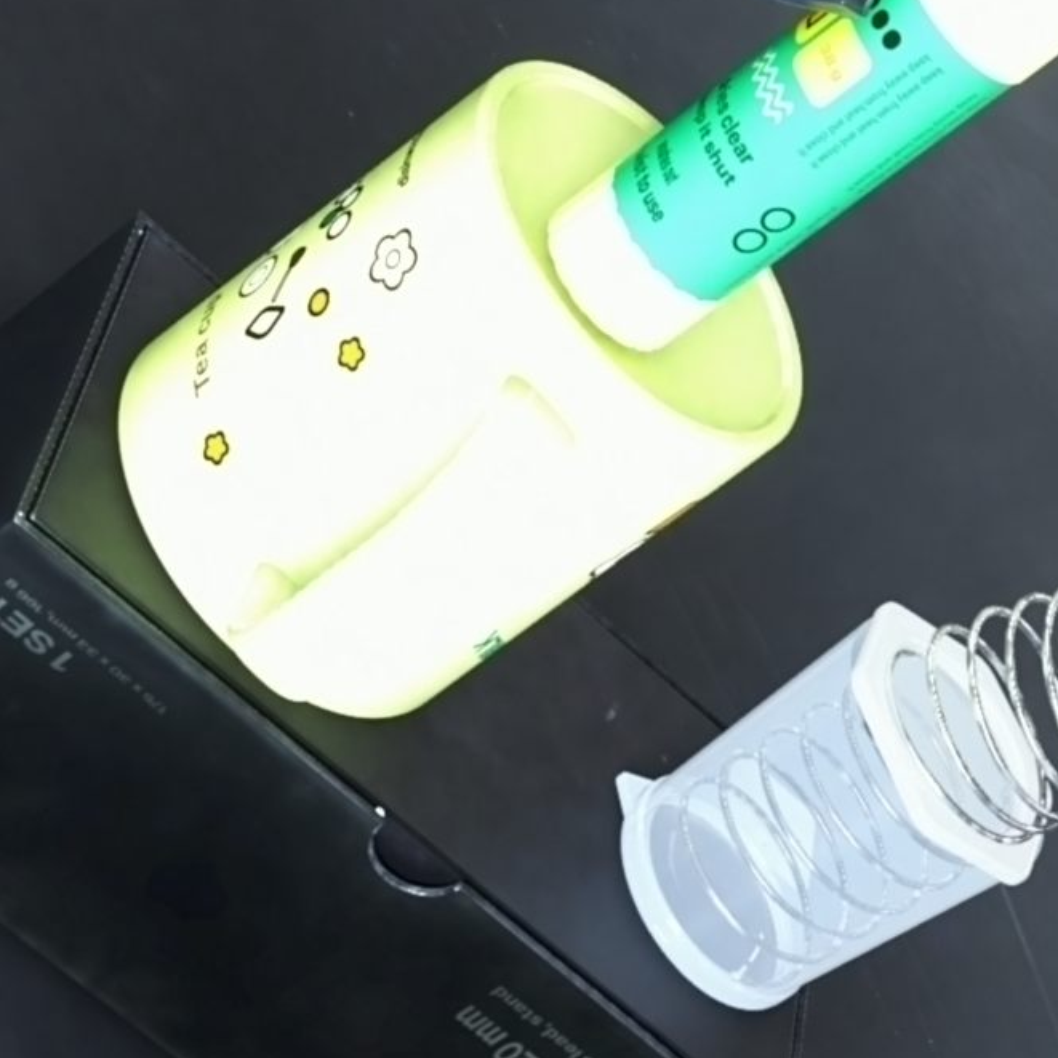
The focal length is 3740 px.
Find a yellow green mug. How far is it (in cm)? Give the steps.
Pixel: (376, 447)
Opposite edges: (313, 216), (590, 580)
Apparent size = √((590 - 313)² + (580 - 216)²) = 457 px
Real size ≈ 8.2 cm
Distance = focal length × real size / apparent size = 3740 × 8.2 / 457 = 67.1 cm
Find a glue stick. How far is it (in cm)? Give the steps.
Pixel: (650, 221)
Opposite edges: (714, 88), (820, 227)
Apparent size = √((820 - 714)² + (227 - 88)²) = 175 px
Real size ≈ 3.0 cm
Distance = focal length × real size / apparent size = 3740 × 3.0 / 175 = 64.1 cm
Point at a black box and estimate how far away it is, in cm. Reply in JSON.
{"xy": [111, 796], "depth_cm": 68.1}
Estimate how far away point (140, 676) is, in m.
0.665
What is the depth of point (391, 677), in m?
0.683
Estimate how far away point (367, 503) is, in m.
0.656
